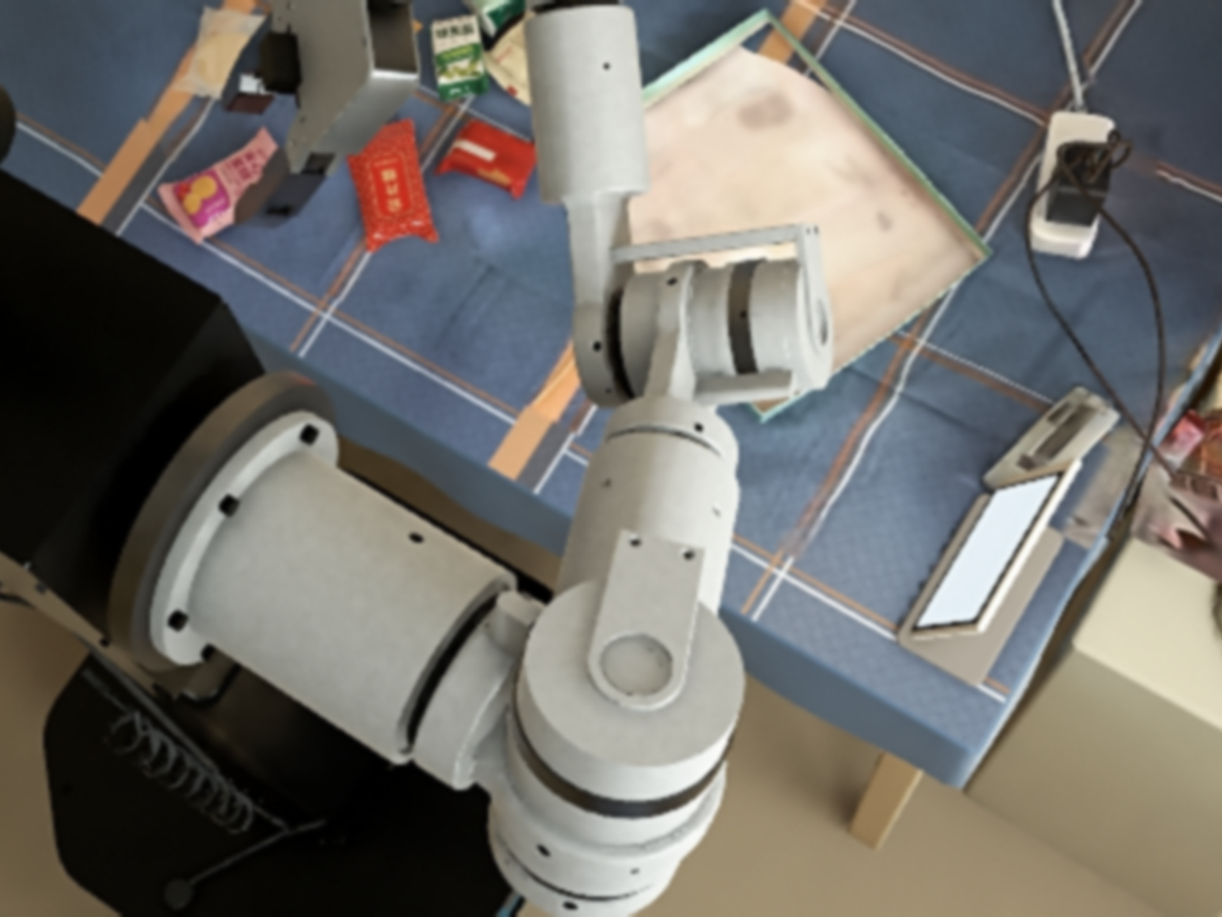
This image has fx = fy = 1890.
- Any idea how wide the white rectangular screen is? (in cm)
= 7
- how long the white rectangular screen in real life
(in cm)
= 25
- Between the white rectangular screen and the red patterned snack pack located at (390, 179), what's closest to the camera?
= white rectangular screen
- Estimate the camera's range to the red snack pack located at (474, 143). (in cm)
= 161
